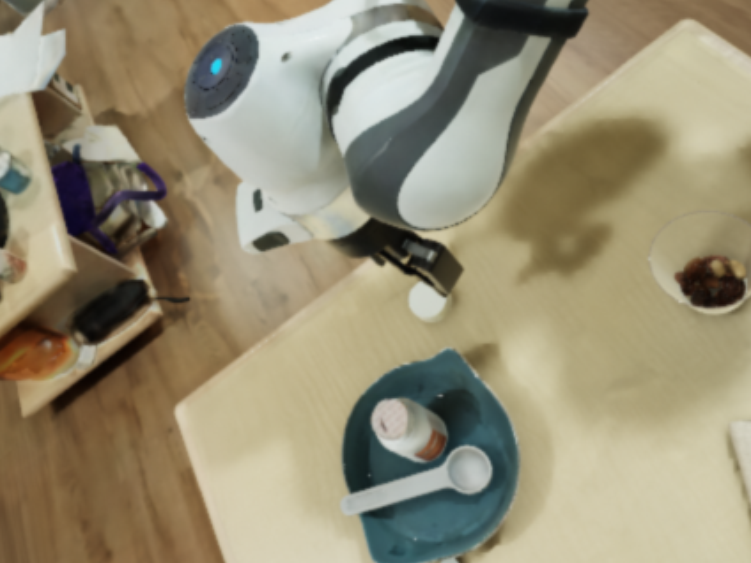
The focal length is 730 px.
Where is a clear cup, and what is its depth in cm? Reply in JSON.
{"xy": [698, 229], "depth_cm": 64.6}
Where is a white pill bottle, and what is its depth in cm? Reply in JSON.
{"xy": [406, 438], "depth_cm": 66.2}
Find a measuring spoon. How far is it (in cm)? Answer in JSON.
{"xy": [468, 471], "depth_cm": 69.1}
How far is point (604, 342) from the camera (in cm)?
68.8
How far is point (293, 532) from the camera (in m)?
0.767
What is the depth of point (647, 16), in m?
1.671
